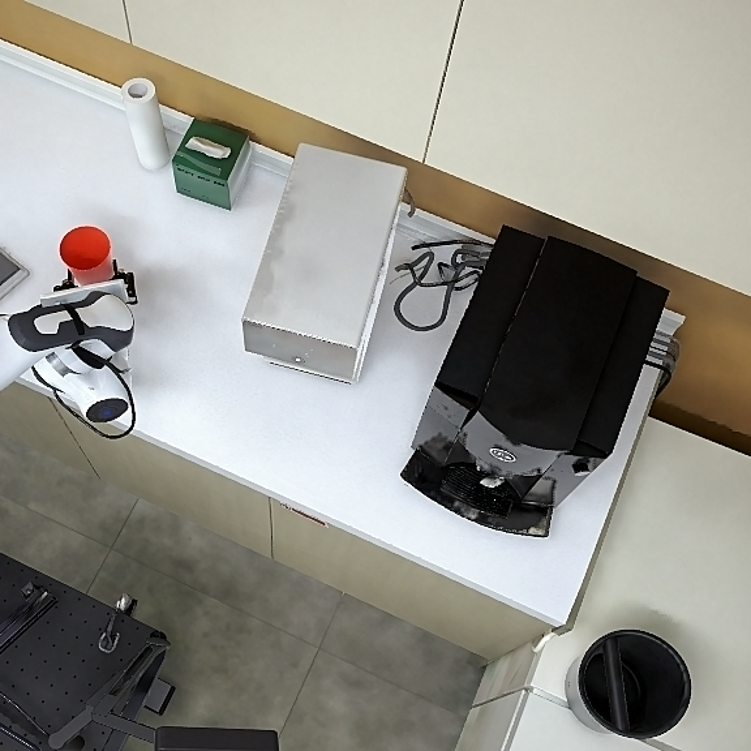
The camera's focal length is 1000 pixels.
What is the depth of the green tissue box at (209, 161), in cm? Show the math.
Physical size: about 15.2 cm
Edge pixels: (197, 199), (221, 126)
Apparent size = sqrt((221 - 197)^2 + (199 - 126)^2) = 77 px
Depth = focal length * physical size / apparent size = 1000 * 15.2 / 77 = 197.4 cm
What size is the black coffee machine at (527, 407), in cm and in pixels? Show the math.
Physical size: about 50.1 cm
Edge pixels: (480, 525), (590, 250)
Apparent size = sqrt((590 - 480)^2 + (525 - 250)^2) = 296 px
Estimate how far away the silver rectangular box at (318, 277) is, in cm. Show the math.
Physical size: about 34.9 cm
Edge pixels: (294, 369), (352, 154)
Apparent size = sqrt((352 - 294)^2 + (369 - 154)^2) = 223 px
Depth = focal length * physical size / apparent size = 1000 * 34.9 / 223 = 156.5 cm
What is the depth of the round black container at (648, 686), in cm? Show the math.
Physical size: about 17.4 cm
Edge pixels: (597, 721), (671, 646)
Apparent size = sqrt((671 - 597)^2 + (721 - 646)^2) = 105 px
Depth = focal length * physical size / apparent size = 1000 * 17.4 / 105 = 165.7 cm
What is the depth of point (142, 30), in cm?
125.4
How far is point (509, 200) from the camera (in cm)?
179.1
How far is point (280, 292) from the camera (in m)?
1.478
